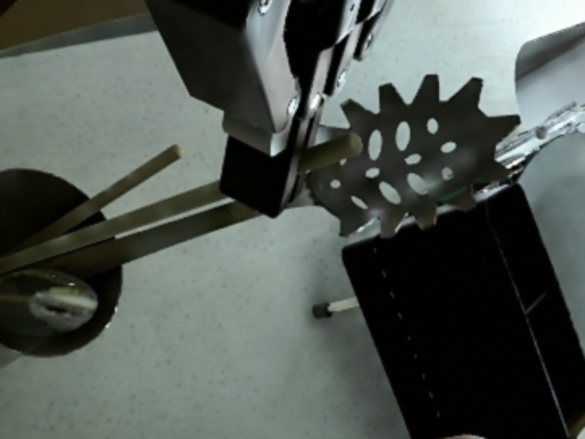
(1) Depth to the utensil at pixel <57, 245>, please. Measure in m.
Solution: 0.337 m, roughly.
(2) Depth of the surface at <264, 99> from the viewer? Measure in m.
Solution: I'd estimate 0.209 m.
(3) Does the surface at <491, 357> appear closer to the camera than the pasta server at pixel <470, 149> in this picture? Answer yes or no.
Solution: No
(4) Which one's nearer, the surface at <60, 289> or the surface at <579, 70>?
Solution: The surface at <60, 289> is closer to the camera.
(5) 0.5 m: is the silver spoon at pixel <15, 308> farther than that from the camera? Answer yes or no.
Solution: No
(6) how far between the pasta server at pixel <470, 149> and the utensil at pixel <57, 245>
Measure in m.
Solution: 0.177 m
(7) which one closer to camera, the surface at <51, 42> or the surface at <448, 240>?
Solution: The surface at <448, 240>.
